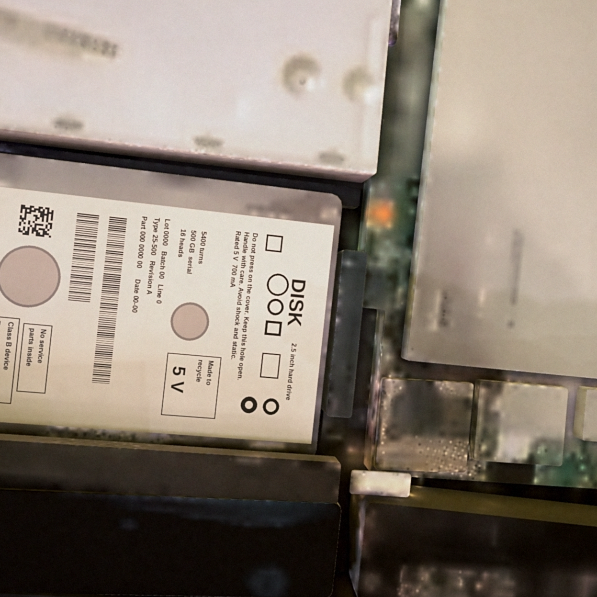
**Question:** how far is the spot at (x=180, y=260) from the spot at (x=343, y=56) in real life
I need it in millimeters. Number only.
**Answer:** 66

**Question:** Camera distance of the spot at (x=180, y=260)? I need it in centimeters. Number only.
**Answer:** 15.8

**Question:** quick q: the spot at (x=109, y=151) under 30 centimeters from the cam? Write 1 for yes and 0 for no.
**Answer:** 1

